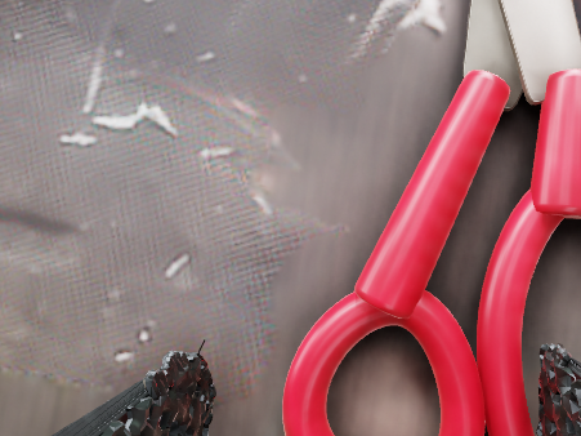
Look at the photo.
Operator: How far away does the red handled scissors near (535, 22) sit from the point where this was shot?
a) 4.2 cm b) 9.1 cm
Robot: b
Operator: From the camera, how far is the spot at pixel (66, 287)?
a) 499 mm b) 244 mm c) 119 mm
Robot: c
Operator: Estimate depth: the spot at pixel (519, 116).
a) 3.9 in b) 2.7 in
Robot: a
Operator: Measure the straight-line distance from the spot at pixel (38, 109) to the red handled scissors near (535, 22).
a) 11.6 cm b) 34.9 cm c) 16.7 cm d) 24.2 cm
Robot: a
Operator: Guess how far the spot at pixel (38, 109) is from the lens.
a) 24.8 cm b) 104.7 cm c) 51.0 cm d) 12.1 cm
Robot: d
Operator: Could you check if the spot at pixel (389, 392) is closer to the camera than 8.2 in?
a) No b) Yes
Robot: b
